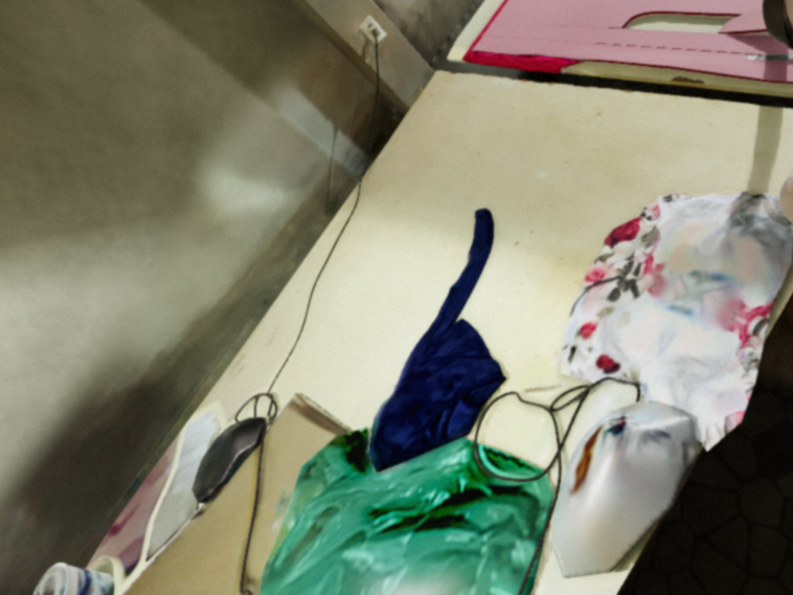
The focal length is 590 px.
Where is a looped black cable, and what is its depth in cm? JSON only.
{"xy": [539, 544], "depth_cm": 137.9}
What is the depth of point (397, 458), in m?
1.75
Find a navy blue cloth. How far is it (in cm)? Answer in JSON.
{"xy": [444, 415], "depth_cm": 172.3}
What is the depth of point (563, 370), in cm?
158.5
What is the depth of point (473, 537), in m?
1.47
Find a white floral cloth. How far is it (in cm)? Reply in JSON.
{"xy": [671, 307], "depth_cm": 147.1}
